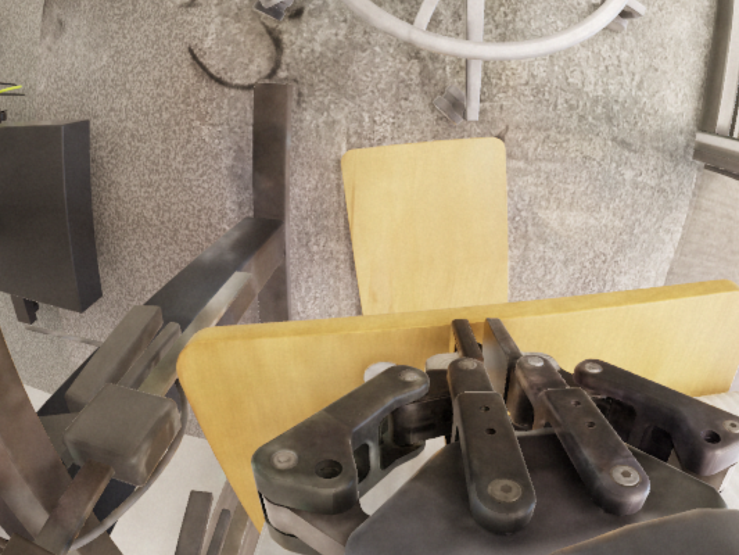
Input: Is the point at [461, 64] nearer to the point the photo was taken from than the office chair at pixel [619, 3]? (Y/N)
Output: N
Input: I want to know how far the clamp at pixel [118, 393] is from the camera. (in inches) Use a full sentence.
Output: The z-distance from the camera to the clamp at pixel [118, 393] is 8.1 inches.
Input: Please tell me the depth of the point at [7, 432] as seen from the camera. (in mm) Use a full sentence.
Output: The depth of the point at [7, 432] is 120 millimeters.
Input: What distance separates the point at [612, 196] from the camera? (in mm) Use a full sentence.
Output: The camera sees the point at [612, 196] at a depth of 795 millimeters.
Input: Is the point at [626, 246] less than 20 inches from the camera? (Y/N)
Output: N
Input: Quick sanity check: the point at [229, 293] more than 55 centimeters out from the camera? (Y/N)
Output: N
